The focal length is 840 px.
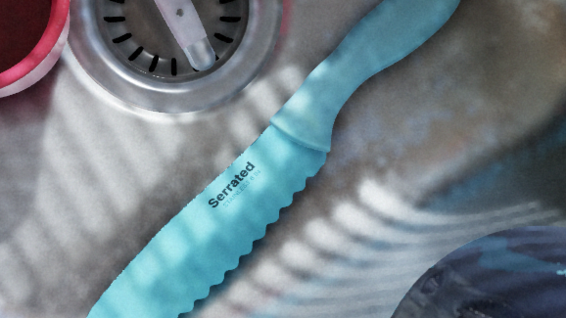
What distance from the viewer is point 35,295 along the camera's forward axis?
0.414 metres

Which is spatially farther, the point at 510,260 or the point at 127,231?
the point at 127,231

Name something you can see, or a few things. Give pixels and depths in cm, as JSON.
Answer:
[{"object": "blue knife", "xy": [383, 42], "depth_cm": 42.0}, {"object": "sink drain strainer", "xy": [235, 73], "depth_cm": 43.3}]

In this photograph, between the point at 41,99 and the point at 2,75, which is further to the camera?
the point at 41,99

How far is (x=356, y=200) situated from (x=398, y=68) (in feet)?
0.236

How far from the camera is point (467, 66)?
0.442 metres

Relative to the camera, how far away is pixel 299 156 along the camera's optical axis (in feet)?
1.381

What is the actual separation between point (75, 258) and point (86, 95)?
0.082 meters

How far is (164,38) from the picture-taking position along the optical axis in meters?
0.453

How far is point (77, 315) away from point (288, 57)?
0.169 metres

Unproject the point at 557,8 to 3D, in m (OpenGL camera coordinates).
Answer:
(0.141, 0.078, -0.434)

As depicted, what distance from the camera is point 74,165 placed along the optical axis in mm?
419

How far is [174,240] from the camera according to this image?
0.414 metres

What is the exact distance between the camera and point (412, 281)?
1.197 feet

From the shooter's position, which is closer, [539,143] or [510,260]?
[510,260]

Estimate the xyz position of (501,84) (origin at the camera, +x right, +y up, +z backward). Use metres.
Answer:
(0.115, 0.039, -0.442)

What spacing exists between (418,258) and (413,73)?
105 mm

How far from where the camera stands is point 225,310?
415 millimetres
